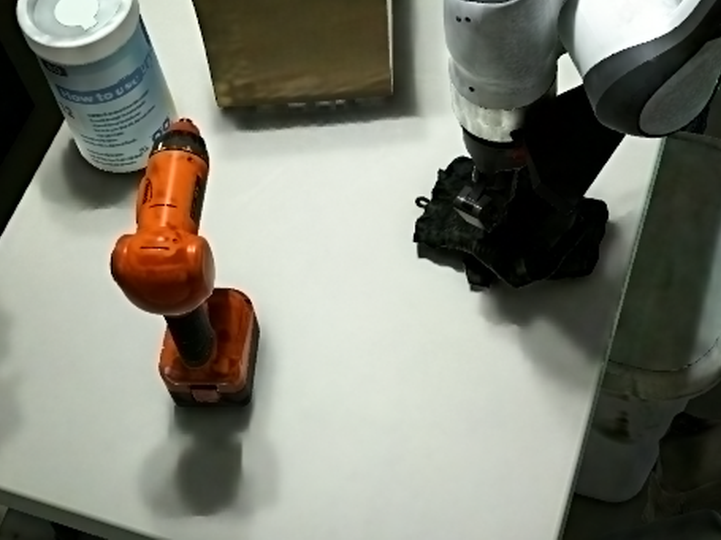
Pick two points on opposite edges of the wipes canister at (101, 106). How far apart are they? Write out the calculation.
True size ≈ 10.5 cm
Edges: (66, 121), (166, 82)
Apparent size = √((166 - 66)² + (121 - 82)²) = 107 px
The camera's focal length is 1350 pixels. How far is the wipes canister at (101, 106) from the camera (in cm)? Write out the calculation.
Distance from the camera = focal length · true size / apparent size = 1350 · 10.5 / 107 = 132.5 cm
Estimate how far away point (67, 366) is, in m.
1.274
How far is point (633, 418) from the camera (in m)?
1.683
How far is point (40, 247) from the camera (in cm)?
134.9
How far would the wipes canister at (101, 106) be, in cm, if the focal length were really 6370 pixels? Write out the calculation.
Distance from the camera = focal length · true size / apparent size = 6370 · 10.5 / 107 = 625.1 cm
